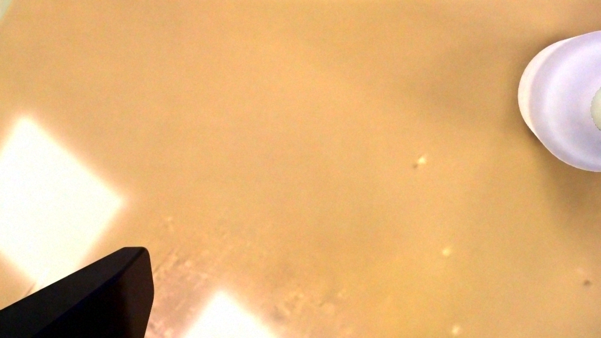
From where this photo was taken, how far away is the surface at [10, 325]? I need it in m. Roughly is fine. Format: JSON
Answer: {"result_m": 0.08}
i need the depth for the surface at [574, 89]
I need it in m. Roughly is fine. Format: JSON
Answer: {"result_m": 0.16}
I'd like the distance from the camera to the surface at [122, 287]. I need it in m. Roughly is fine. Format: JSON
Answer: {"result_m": 0.10}
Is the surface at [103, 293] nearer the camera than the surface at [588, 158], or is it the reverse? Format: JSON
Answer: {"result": "surface at [103, 293]"}
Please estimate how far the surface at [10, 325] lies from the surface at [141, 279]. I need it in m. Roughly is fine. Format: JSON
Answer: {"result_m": 0.03}
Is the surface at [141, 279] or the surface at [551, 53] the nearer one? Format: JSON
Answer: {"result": "surface at [141, 279]"}
